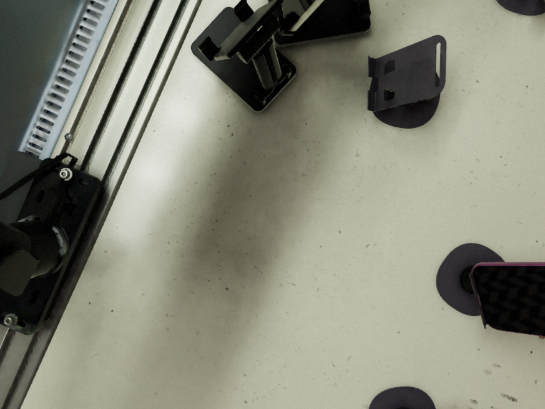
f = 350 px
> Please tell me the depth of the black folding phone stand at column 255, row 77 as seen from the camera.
Approximately 0.408 metres.
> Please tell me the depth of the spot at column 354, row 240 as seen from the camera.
Approximately 0.422 metres.
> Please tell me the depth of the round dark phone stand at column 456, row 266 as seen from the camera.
Approximately 0.422 metres.
